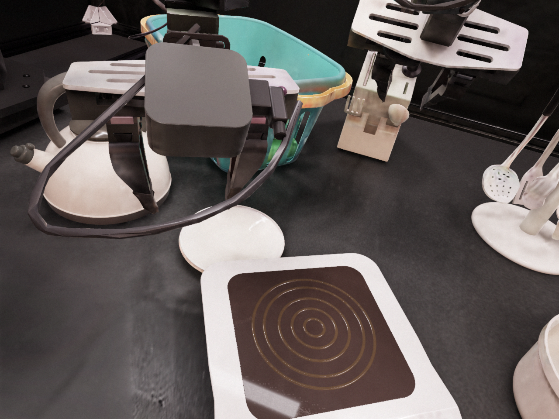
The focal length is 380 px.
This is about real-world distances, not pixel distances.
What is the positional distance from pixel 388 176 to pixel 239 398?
375mm

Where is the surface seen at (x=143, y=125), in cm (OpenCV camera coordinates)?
(-13.6, -8.4, 38.2)

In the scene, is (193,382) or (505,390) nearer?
(193,382)

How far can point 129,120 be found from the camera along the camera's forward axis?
9.84 inches

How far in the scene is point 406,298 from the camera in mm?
352

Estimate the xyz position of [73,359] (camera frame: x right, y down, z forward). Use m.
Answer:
(-0.141, 0.103, 0.261)

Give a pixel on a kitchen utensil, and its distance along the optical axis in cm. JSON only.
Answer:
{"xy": [529, 196], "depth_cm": 41.2}

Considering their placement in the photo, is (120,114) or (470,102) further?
(470,102)

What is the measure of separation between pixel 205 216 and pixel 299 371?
146mm

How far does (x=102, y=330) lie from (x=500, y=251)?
404mm

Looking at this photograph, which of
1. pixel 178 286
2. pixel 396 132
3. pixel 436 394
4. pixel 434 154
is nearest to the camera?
pixel 436 394

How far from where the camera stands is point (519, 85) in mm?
637

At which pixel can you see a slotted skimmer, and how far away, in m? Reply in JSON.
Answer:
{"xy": [514, 183], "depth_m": 0.453}

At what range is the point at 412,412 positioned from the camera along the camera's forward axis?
0.234m

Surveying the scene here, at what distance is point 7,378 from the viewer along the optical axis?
9.65 inches

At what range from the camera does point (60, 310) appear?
0.944 ft

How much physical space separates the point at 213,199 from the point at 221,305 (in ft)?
0.562

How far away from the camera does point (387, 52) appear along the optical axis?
340 mm

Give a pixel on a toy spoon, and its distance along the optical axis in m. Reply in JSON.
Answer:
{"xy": [401, 112], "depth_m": 0.462}

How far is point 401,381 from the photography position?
0.816 feet
